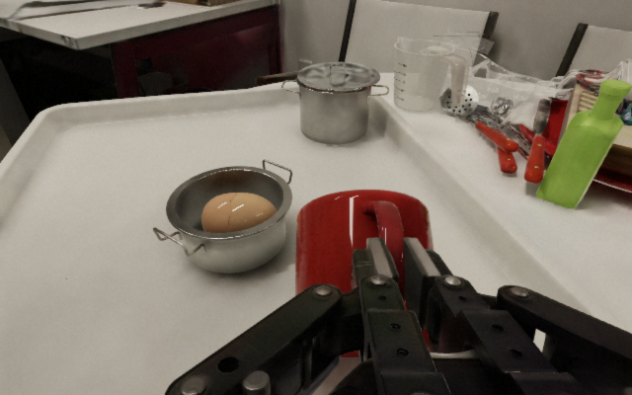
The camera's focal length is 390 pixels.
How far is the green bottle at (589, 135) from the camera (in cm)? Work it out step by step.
Real size ≈ 12.3 cm
Endpoints: (552, 203), (620, 80)
Size in the image = √((620 - 552)² + (203 - 80)²) = 141 px
Distance = focal length × real size / size in the image = 390 × 12.3 / 141 = 34.0 cm
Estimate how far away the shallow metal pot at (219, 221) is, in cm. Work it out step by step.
Real size ≈ 9.8 cm
Endpoints: (156, 234), (289, 208)
Size in the image = √((289 - 156)² + (234 - 208)²) = 136 px
Distance = focal length × real size / size in the image = 390 × 9.8 / 136 = 28.1 cm
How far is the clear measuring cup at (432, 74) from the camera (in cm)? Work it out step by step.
Real size ≈ 10.3 cm
Endpoints: (394, 74), (468, 75)
Size in the image = √((468 - 394)² + (75 - 74)²) = 74 px
Distance = focal length × real size / size in the image = 390 × 10.3 / 74 = 54.3 cm
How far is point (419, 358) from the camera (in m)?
0.08
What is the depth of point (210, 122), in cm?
53.1
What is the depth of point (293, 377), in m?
0.10
